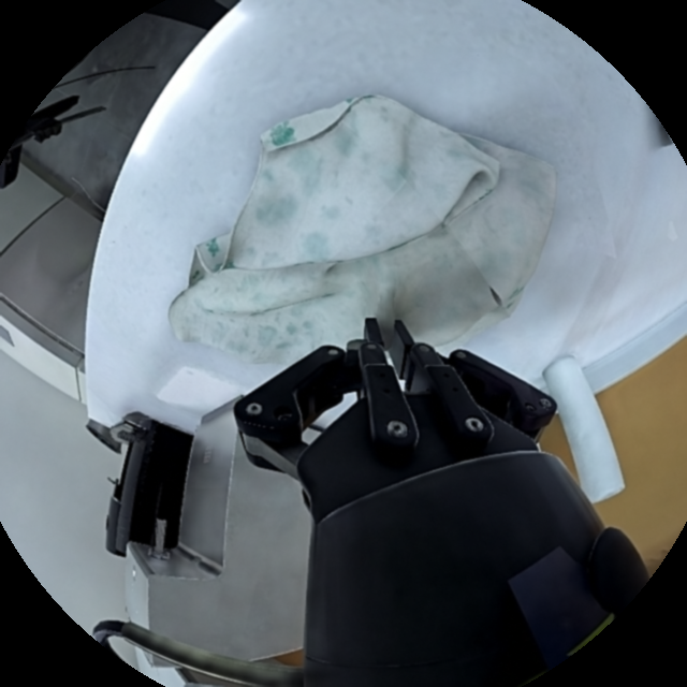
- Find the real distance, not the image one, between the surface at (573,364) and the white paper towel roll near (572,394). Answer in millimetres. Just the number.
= 50
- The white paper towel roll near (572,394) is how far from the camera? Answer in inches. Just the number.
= 10.7
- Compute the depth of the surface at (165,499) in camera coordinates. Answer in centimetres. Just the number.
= 40.2
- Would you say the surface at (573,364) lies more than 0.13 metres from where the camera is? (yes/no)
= yes
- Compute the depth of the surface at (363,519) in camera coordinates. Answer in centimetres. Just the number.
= 3.9
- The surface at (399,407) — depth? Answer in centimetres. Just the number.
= 7.9
